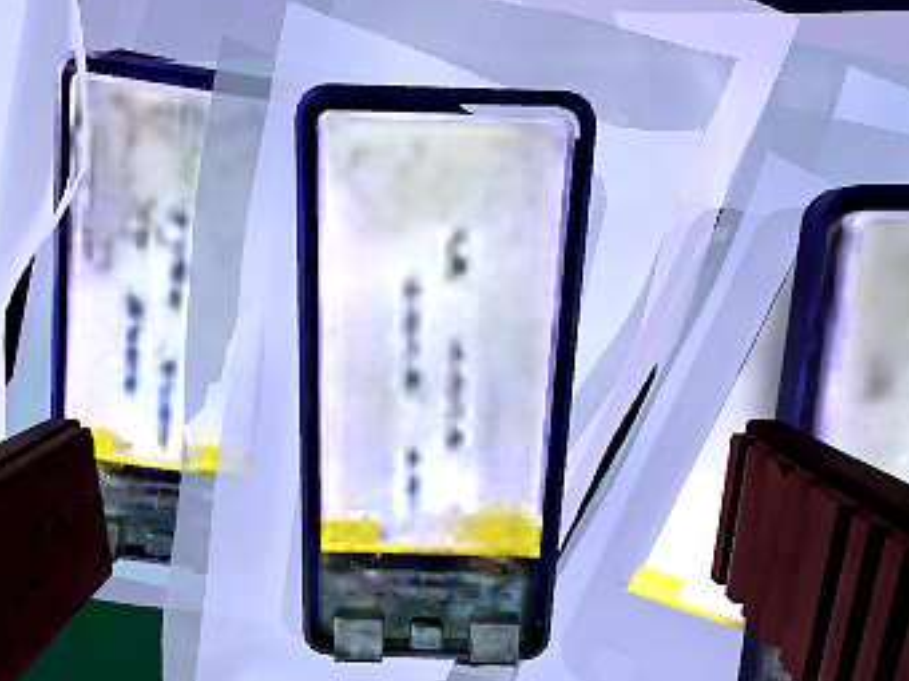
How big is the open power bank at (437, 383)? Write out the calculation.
Physical size ≈ 14.1 cm
Edge pixels: (429, 659), (446, 88)
Apparent size = √((446 − 429)² + (659 − 88)²) = 571 px
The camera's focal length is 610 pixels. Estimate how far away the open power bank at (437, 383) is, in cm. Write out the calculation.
Distance = focal length × physical size / apparent size = 610 × 14.1 / 571 = 15.1 cm
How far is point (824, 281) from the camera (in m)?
0.141
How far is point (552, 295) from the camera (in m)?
0.137
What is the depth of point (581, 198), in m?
0.137
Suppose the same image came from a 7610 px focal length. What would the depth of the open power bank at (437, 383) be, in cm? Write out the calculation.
Distance = focal length × physical size / apparent size = 7610 × 14.1 / 571 = 187.9 cm
